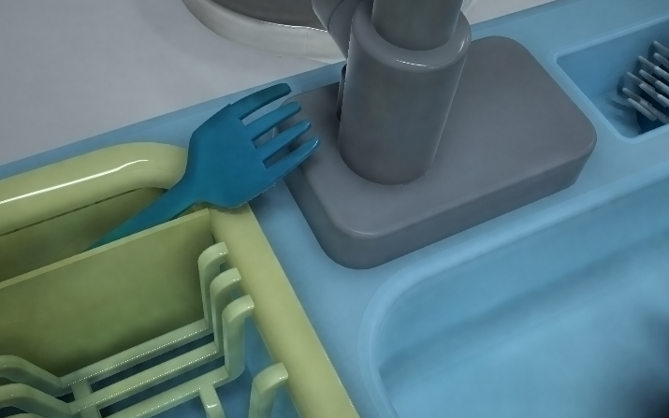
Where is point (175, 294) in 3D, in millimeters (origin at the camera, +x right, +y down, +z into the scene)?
(-44, 24, 188)

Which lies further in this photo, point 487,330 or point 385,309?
point 487,330

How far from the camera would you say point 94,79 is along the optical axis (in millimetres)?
329

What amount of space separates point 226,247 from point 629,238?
0.478ft

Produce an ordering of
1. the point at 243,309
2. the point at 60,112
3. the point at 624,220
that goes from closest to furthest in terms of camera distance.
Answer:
the point at 243,309, the point at 624,220, the point at 60,112

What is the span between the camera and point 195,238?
0.176 meters

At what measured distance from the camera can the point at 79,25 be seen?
348 millimetres

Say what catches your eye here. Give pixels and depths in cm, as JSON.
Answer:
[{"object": "blue toy fork", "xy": [221, 172], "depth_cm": 16.9}]

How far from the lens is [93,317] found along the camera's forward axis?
178 mm

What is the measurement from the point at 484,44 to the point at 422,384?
0.354 feet

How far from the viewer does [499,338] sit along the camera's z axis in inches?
9.02

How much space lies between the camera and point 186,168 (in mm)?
172

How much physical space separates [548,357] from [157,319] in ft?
0.420

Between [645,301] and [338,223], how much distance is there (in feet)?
0.457

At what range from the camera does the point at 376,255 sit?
17.0 centimetres

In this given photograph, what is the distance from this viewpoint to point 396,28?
136 millimetres

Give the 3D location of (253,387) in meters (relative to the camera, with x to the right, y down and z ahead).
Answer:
(-0.019, 0.041, 0.155)

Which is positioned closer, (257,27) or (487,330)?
(487,330)
